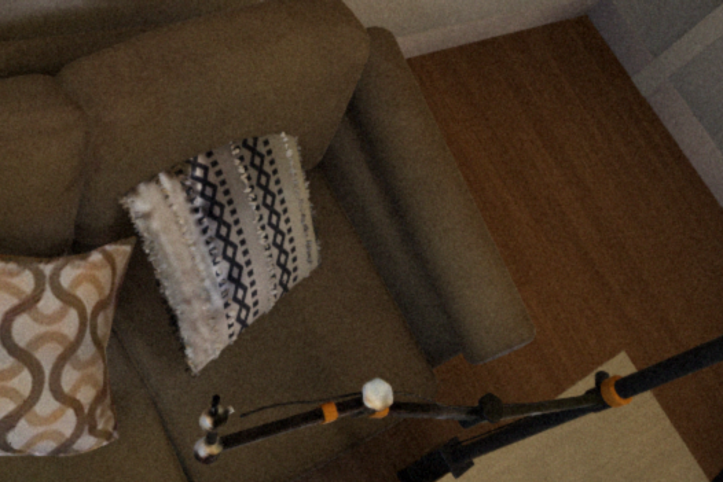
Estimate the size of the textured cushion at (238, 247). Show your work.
Physical span ≈ 38.0 cm
Edges: (201, 153), (265, 314)
Apparent span = sqrt((265 - 201)^2 + (314 - 153)^2) = 173 px
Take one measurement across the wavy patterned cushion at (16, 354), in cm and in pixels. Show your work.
Physical span ≈ 36.4 cm
Edges: (11, 255), (23, 455)
Apparent span = sqrt((23 - 11)^2 + (455 - 255)^2) = 200 px
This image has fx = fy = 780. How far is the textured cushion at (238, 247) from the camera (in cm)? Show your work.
Distance = focal length * physical span / apparent span = 780 * 38.0 / 173 = 171.3 cm
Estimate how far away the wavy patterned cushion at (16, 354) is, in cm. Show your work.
Distance = focal length * physical span / apparent span = 780 * 36.4 / 200 = 142.0 cm
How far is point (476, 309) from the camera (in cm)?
186.3
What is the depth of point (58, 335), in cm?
141.3
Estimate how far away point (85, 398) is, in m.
1.472
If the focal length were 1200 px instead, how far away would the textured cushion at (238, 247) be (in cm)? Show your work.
Distance = focal length * physical span / apparent span = 1200 * 38.0 / 173 = 263.6 cm
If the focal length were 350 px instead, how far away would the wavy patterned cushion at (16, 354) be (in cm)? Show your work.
Distance = focal length * physical span / apparent span = 350 * 36.4 / 200 = 63.7 cm
